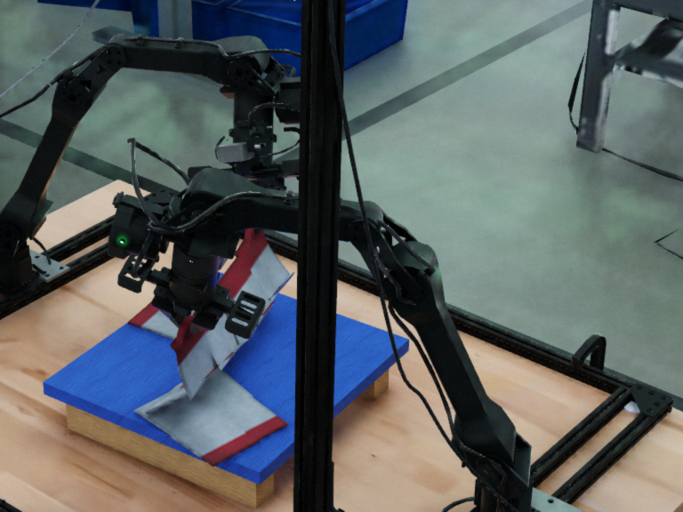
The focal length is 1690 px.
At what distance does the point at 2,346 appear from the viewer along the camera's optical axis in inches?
99.21

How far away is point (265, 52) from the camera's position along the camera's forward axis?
2.256 metres

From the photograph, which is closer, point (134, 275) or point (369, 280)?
point (134, 275)

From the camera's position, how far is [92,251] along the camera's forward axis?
8.951 feet

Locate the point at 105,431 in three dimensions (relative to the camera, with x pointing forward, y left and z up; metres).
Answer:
(2.299, 0.322, -0.239)

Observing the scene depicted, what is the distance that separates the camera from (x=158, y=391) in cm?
228.1

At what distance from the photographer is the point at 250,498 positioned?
2193mm

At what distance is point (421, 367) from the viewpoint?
2.488m

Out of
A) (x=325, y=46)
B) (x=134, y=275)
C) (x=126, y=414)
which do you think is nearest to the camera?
(x=325, y=46)

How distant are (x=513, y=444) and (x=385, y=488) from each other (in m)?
0.231

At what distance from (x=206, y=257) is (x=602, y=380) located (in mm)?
722

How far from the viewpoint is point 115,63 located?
2.381m

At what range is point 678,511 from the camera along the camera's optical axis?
7.289 feet

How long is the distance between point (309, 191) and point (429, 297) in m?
0.405

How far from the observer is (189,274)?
200.9 cm

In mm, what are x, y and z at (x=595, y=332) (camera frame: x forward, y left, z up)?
(4144, -624, -187)

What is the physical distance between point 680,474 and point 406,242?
0.565 meters

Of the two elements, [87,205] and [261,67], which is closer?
[261,67]

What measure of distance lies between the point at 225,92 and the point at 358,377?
17.61 inches

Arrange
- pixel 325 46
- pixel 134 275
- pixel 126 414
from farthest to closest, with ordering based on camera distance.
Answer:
pixel 126 414 → pixel 134 275 → pixel 325 46

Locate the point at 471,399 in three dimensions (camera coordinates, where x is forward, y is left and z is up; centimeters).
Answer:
(203.9, -15.8, -17.4)

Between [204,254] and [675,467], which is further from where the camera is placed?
[675,467]

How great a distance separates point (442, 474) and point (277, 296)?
40.0 cm
